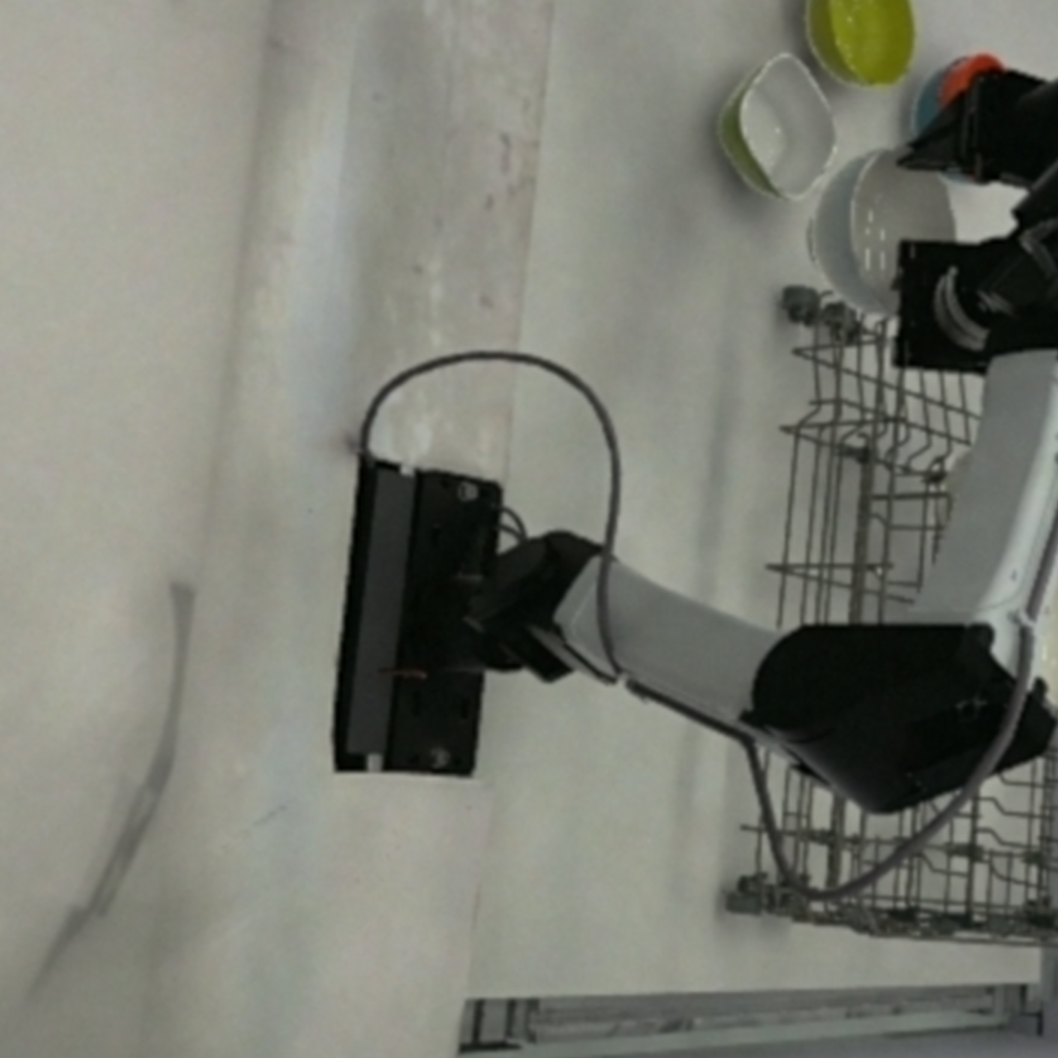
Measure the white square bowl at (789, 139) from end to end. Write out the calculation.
Real size ≈ 10.6 cm
Edges: (744, 78), (815, 184)
Apparent size = sqrt((815 - 744)^2 + (184 - 78)^2) = 128 px
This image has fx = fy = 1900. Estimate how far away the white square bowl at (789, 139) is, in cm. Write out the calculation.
Distance from the camera = focal length * real size / apparent size = 1900 * 10.6 / 128 = 157.3 cm
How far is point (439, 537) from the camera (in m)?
1.255
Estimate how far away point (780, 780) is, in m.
1.500
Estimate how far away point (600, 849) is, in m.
1.360
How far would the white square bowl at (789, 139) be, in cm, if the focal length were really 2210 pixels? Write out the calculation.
Distance from the camera = focal length * real size / apparent size = 2210 * 10.6 / 128 = 183.0 cm
